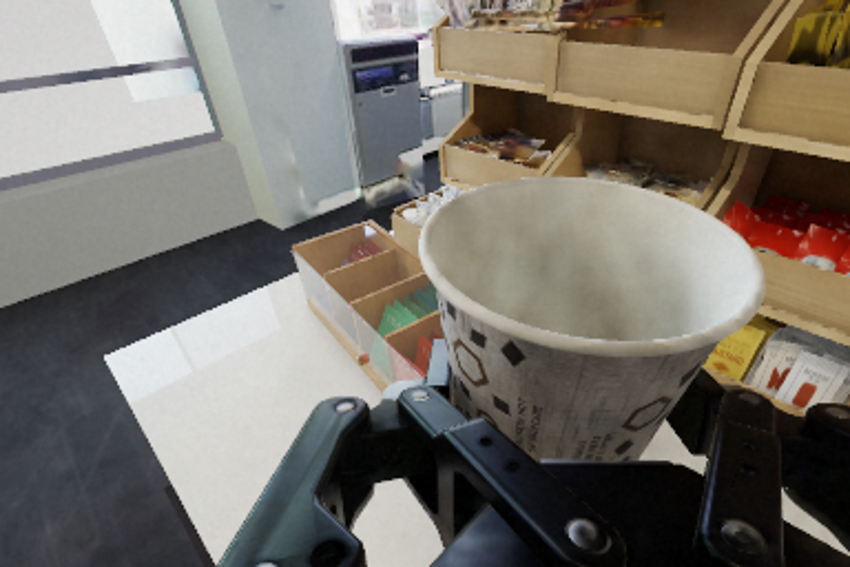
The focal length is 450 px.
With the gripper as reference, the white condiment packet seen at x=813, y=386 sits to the right.
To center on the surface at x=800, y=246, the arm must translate right.
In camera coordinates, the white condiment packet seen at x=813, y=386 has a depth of 15.7 inches.
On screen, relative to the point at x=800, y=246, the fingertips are lower.
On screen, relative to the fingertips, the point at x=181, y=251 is higher.
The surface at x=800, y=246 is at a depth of 15.0 inches.
